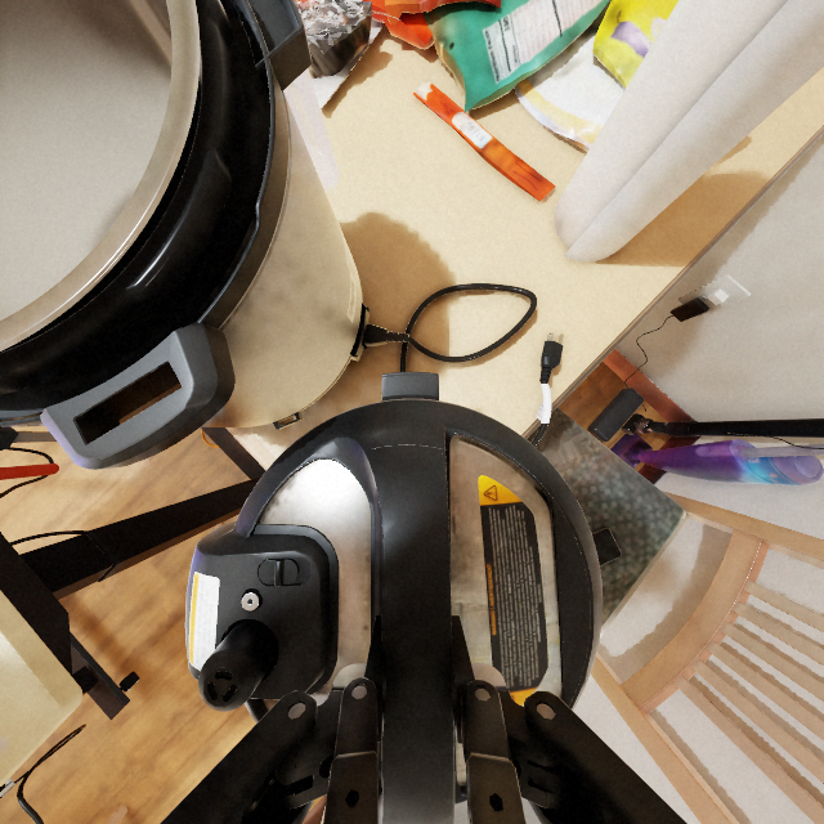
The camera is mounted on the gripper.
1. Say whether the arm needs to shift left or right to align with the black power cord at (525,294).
The answer is right.
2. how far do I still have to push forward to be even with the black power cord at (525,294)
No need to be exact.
Still 0.17 m.
